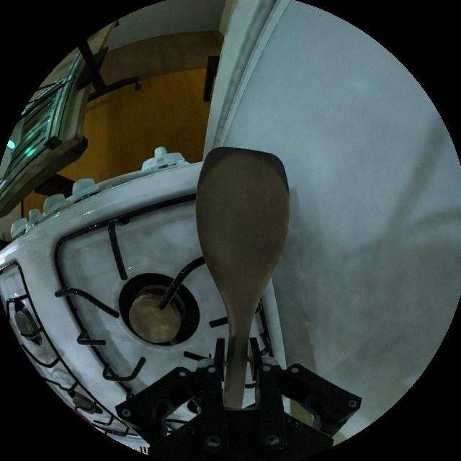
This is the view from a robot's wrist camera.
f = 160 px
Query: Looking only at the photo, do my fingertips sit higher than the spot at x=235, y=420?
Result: yes
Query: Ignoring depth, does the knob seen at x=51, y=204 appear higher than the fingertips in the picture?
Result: yes
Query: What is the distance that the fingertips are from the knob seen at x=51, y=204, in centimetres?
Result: 32 centimetres
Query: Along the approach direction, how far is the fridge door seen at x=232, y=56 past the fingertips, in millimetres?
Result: 15 millimetres
